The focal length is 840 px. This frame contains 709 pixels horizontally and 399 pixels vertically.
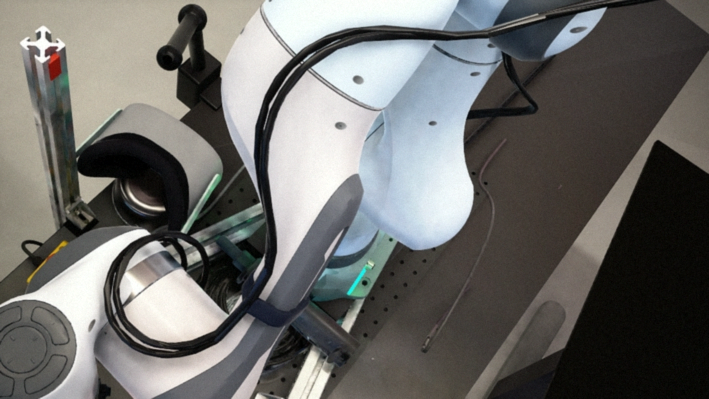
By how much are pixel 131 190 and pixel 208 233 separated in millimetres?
123

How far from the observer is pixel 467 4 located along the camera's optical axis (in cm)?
59.3

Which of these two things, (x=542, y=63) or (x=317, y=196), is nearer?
(x=317, y=196)

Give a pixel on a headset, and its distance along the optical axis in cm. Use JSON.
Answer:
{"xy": [144, 132], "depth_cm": 112.5}

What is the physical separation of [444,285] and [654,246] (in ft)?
1.270

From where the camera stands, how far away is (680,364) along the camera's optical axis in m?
1.337

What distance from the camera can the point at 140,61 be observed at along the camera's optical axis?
2119 millimetres

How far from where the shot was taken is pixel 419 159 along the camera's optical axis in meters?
0.810

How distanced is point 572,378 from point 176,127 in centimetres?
69.9

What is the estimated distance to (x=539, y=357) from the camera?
2016 millimetres

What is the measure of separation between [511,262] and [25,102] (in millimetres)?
1280

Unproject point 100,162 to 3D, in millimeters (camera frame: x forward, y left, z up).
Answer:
(1171, 354, 52)

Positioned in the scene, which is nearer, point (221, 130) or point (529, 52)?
point (529, 52)

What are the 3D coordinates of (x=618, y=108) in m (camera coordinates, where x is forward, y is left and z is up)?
(1.495, -0.469, 0.162)

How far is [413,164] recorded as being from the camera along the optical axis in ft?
2.667

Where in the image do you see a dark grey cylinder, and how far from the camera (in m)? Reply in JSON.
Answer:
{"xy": [318, 327], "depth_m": 1.132}

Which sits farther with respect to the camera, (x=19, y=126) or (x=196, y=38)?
(x=19, y=126)

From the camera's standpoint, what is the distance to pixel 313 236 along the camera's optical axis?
58.0cm

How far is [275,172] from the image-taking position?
56.5cm
